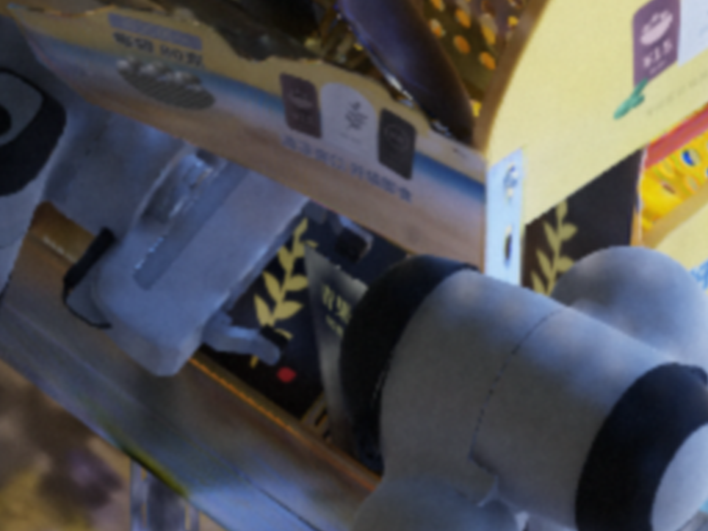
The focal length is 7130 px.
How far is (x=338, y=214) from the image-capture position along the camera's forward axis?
4.45 m

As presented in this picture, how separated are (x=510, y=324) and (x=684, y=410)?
0.11 metres

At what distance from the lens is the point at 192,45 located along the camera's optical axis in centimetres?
430.8

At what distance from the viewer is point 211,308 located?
4401 millimetres

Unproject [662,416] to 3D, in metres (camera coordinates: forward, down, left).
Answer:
(3.774, 0.080, -0.163)

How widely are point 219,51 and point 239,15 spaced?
0.126 ft

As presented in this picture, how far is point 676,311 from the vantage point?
3.88 meters

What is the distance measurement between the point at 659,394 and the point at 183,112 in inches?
25.55

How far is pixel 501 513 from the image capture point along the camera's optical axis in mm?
3809

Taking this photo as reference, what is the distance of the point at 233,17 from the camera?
4.33 m

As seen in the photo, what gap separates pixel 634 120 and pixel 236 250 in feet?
0.92

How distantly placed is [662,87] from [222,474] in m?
0.47

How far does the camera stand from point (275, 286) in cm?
455.6

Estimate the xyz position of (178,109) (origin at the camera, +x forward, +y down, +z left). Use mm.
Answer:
(4353, -95, 107)

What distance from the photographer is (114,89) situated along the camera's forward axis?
4.37 meters

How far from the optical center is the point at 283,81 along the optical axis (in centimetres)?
428.2

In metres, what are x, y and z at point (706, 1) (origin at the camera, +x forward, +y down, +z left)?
(4.298, -0.159, -0.212)
